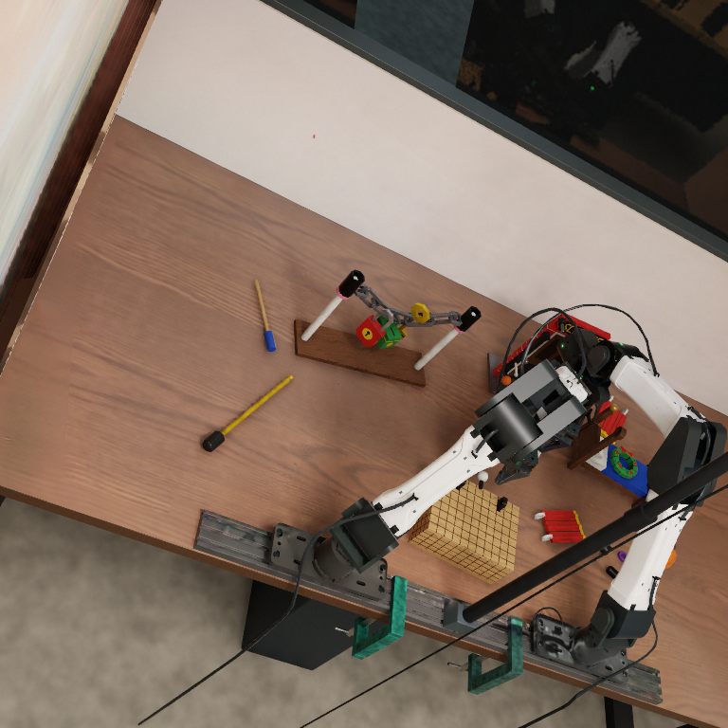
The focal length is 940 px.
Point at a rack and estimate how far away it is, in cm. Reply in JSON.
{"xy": [310, 337], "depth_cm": 172.0}
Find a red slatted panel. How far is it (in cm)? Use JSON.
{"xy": [566, 530], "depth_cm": 180.1}
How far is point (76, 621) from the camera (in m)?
1.992
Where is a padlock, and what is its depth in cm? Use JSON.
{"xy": [373, 333], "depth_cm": 168.7}
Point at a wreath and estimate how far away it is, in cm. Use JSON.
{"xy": [617, 466], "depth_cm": 190.9}
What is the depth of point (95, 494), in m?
1.353
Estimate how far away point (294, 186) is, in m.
1.878
